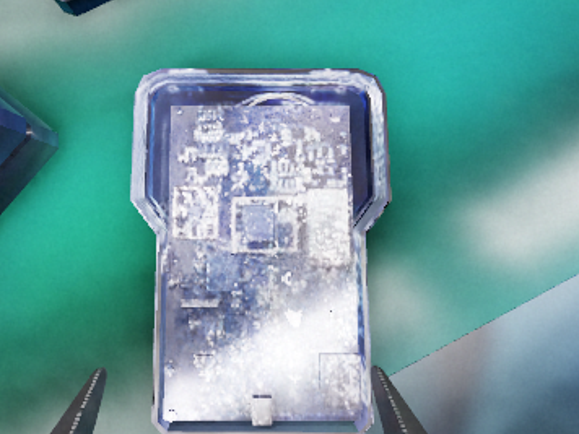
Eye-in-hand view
(1) Distance of pixel <366, 88> from camera < 0.3 m?
Solution: Yes.
(2) Find the distance between the circuit board located at <313, 169> and the camera. Use m. Leave out the unit.
Solution: 0.140
(3) Looking at this photo, what's the depth of pixel <329, 13>? Use m. Leave out the unit.
Solution: 0.162
(4) What's nearer the camera in this picture, pixel <314, 220> or pixel <413, 251>?
Solution: pixel <314, 220>
(5) Please estimate how far the circuit board located at <313, 169> lies from pixel <314, 220>. Use m. Leave out the unit.
Solution: 0.021
(6) please estimate depth for pixel <361, 10>
Use m. Leave out the unit.
Solution: 0.165
(7) At what distance from the camera does pixel <264, 397> appear? Use m. Leave out the unit.
Solution: 0.134
(8) Please report the distance between the lens and pixel <503, 212>. Use m. Leave out the unit.
Solution: 0.175
